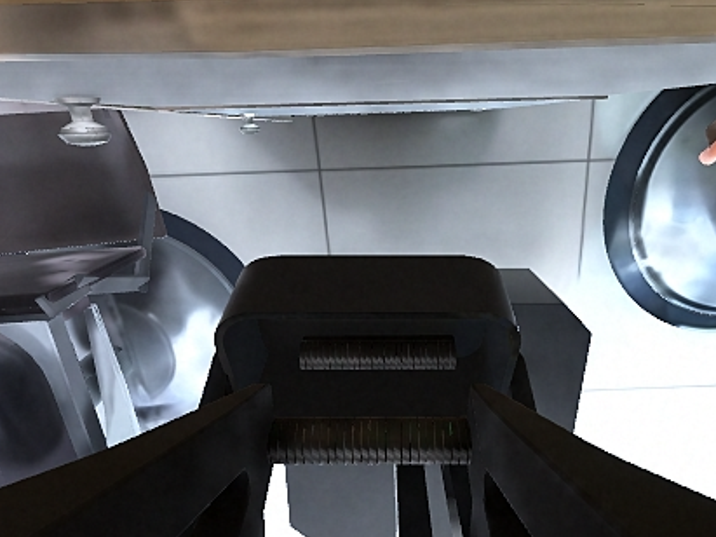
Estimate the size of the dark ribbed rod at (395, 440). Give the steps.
True size ≈ 3.5 cm
Endpoints: (268, 440), (471, 440)
Size in pixels = 471 - 268 = 203 px
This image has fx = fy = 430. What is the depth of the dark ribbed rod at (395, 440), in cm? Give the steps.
Distance = focal length · true size / size in pixels = 430 · 3.5 / 203 = 7.4 cm
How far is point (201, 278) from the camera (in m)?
0.986
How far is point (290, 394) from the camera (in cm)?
10.0
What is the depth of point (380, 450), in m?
0.073
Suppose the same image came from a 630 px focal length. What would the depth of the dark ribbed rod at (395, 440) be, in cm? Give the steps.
Distance = focal length · true size / size in pixels = 630 · 3.5 / 203 = 10.9 cm
